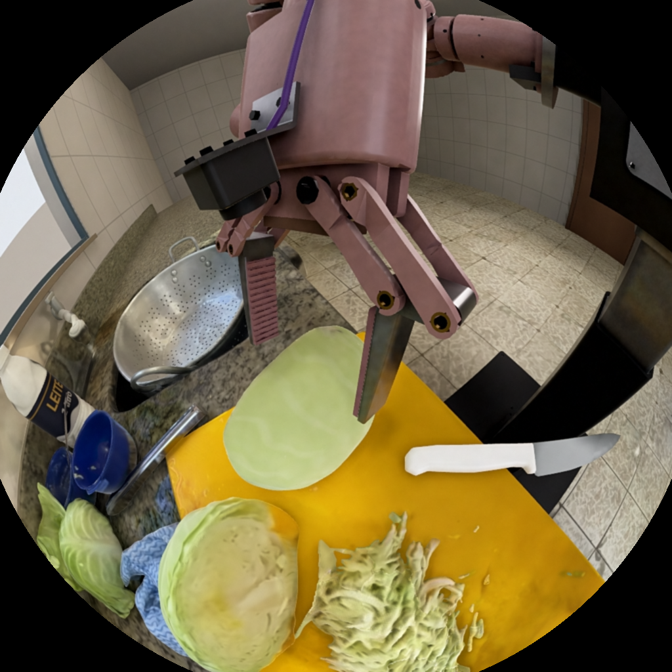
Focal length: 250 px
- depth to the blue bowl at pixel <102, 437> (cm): 23.1
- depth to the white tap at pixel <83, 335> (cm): 26.4
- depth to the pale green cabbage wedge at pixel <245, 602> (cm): 8.8
